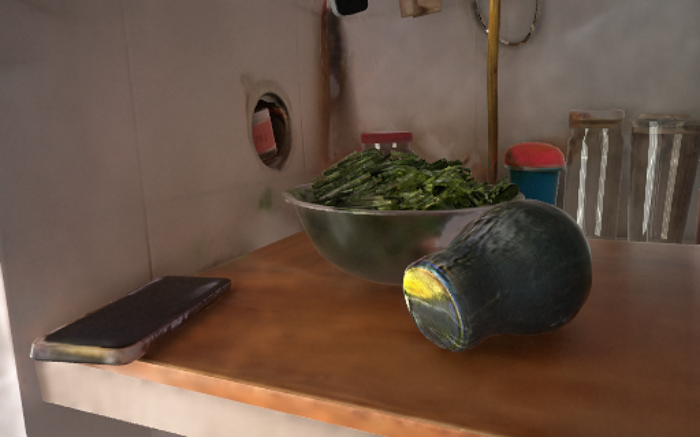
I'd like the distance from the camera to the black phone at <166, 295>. 0.428m.
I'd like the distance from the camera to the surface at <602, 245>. 0.604m.
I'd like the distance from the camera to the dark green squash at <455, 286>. 0.299m.
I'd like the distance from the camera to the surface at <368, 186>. 0.451m.
